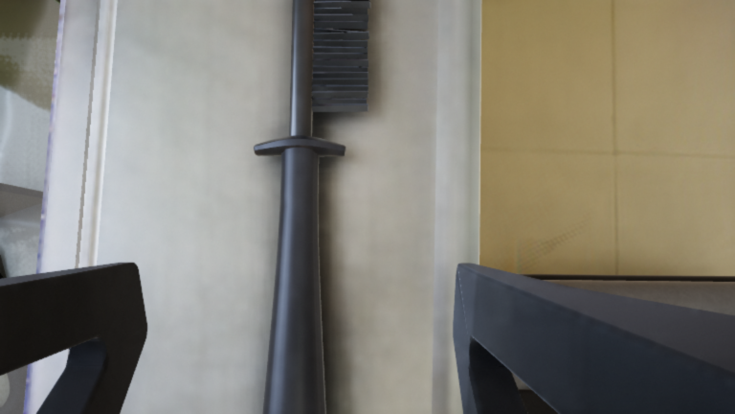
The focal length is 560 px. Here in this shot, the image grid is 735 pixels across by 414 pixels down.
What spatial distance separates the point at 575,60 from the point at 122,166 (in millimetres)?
958

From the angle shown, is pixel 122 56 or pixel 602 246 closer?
pixel 122 56

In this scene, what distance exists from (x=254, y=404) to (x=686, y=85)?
1.042m

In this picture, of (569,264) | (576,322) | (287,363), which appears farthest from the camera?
(569,264)

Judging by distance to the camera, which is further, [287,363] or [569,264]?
[569,264]

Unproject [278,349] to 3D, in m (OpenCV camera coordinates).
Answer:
(-0.021, 0.034, 0.132)

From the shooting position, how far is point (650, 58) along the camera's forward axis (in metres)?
0.970

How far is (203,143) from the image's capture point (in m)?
0.147

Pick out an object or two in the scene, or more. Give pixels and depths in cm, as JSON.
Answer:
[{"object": "black scrub brush", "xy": [336, 66], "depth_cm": 14.3}]

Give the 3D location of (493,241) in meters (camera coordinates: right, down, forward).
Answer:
(0.211, 0.059, 0.936)

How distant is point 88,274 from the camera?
3.06 inches

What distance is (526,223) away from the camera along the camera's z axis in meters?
0.939

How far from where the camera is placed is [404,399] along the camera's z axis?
140 millimetres

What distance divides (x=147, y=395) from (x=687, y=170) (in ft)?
3.328

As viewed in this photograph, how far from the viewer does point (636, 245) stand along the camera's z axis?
3.071ft

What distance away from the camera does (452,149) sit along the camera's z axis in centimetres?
14.6

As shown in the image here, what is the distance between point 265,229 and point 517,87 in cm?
89.3

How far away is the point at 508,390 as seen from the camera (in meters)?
0.080
